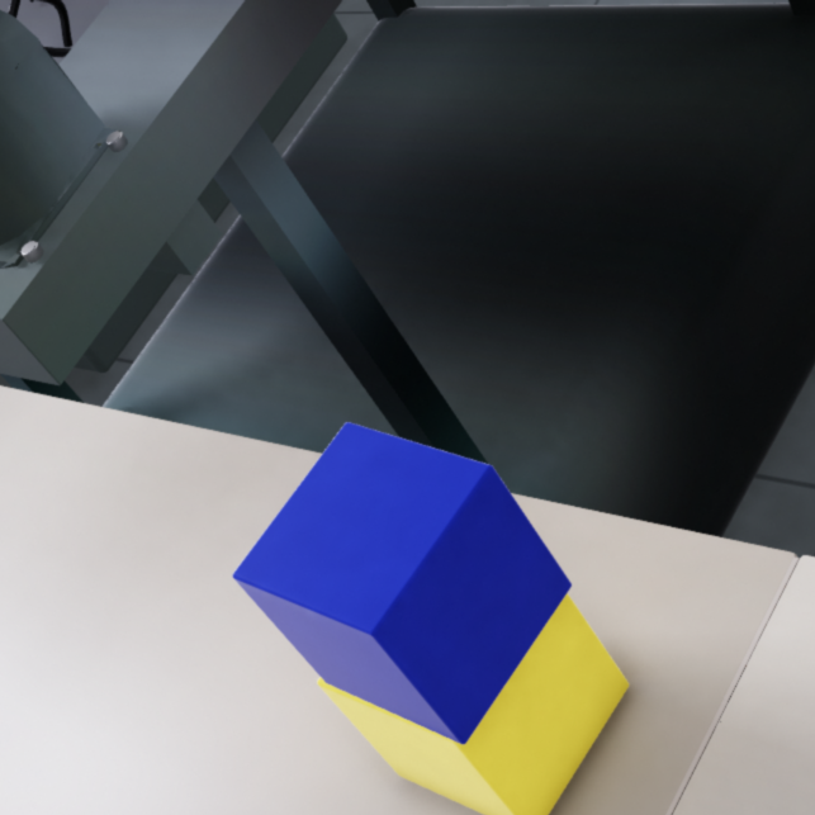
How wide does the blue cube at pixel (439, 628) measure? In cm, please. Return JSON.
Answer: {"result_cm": 8.3}
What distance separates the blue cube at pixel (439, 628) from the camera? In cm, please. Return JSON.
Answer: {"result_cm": 51.0}
